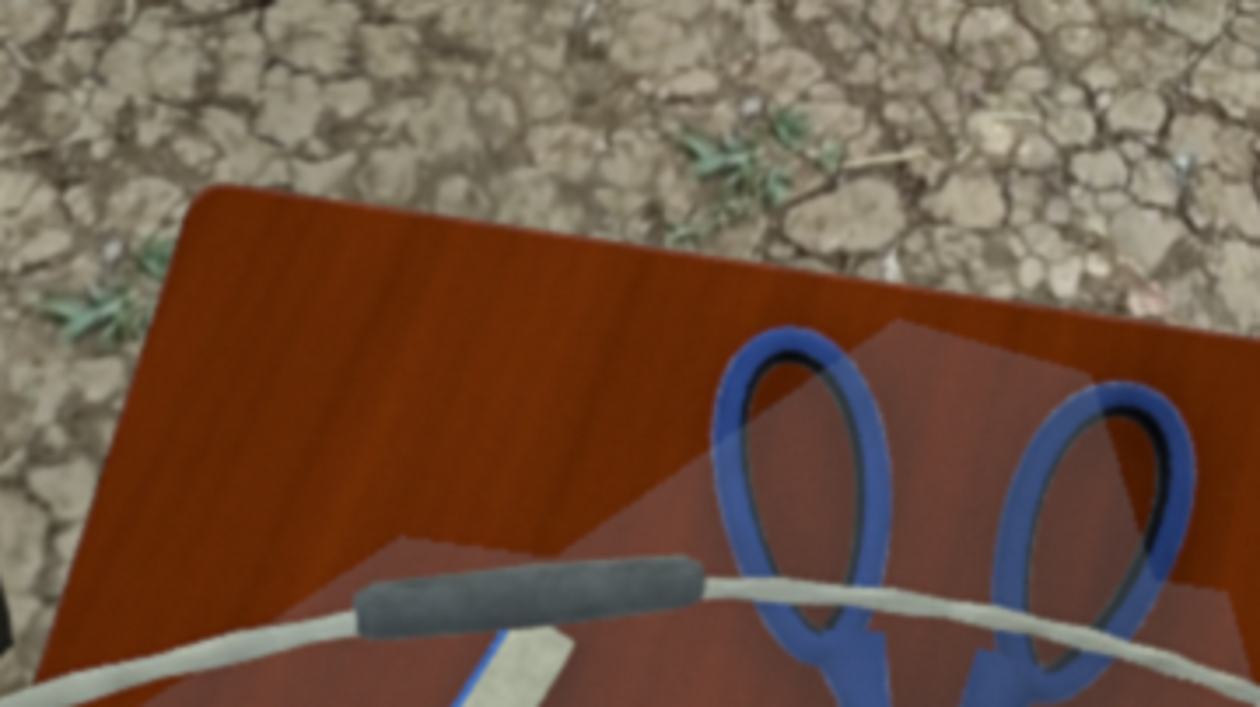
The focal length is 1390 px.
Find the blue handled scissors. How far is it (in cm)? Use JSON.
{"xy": [1163, 558], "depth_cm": 26.0}
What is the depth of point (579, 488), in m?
0.270
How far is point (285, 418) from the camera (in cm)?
27.3
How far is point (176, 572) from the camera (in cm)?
26.2
